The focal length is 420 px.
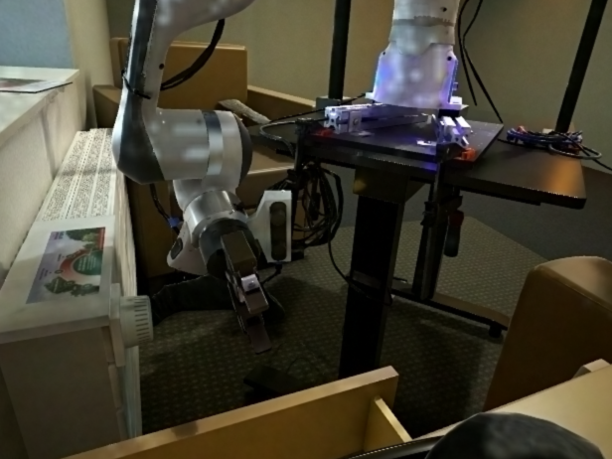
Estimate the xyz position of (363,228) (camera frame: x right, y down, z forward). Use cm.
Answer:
(11.2, -0.3, 82.2)

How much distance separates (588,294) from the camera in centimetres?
41.7

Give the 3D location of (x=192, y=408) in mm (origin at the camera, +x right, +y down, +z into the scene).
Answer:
(-303, 477, 1126)

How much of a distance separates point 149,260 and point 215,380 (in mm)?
493

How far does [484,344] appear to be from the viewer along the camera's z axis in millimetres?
1441

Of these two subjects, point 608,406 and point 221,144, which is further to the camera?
point 221,144

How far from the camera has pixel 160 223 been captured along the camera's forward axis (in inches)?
56.52

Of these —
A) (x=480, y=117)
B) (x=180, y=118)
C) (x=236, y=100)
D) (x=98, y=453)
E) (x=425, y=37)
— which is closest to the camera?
(x=98, y=453)

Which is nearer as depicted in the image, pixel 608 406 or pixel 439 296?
pixel 608 406

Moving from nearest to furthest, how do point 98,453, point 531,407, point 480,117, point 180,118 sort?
1. point 531,407
2. point 98,453
3. point 180,118
4. point 480,117

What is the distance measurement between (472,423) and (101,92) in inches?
69.13

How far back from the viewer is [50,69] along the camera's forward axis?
133.9 centimetres

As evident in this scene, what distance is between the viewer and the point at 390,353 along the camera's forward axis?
1373 mm

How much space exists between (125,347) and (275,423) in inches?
8.12

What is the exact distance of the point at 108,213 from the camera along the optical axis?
74.3 cm

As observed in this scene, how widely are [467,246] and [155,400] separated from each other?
5.390ft

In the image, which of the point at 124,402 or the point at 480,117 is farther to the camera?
the point at 480,117

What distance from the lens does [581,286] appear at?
427 millimetres

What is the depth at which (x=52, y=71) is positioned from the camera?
4.218ft

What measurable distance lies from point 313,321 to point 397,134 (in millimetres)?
872

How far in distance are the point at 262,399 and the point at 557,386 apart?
1.030 m

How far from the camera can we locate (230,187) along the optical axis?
62.5 cm

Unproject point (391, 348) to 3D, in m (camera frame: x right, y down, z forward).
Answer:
(0.285, 0.394, 1.395)
